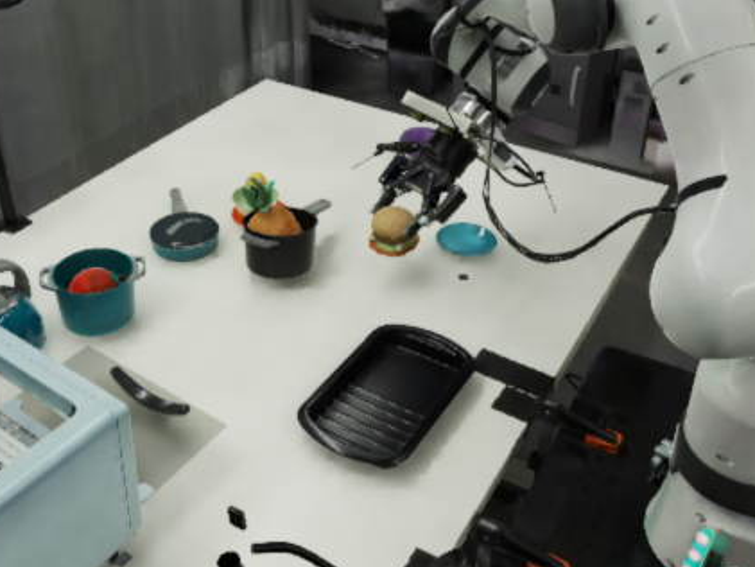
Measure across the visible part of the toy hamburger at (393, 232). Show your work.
Actual span ≈ 7.5 cm
Edges: (393, 206), (393, 256)
Span in pixels = 256 - 206 = 50 px
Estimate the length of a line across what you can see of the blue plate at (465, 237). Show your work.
Actual span ≈ 10.0 cm
Edges: (436, 239), (496, 239)
Span in pixels = 496 - 436 = 60 px
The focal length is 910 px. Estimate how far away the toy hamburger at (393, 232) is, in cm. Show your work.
Depth = focal length * actual span / span in pixels = 910 * 7.5 / 50 = 136.5 cm
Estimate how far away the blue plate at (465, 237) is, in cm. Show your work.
Depth = focal length * actual span / span in pixels = 910 * 10.0 / 60 = 151.7 cm
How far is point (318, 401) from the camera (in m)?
1.144
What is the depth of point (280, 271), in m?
1.375
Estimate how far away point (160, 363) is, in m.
1.246
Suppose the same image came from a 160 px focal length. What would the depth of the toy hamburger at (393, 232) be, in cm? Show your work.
Depth = focal length * actual span / span in pixels = 160 * 7.5 / 50 = 24.0 cm
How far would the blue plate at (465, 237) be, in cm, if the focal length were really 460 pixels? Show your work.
Depth = focal length * actual span / span in pixels = 460 * 10.0 / 60 = 76.7 cm
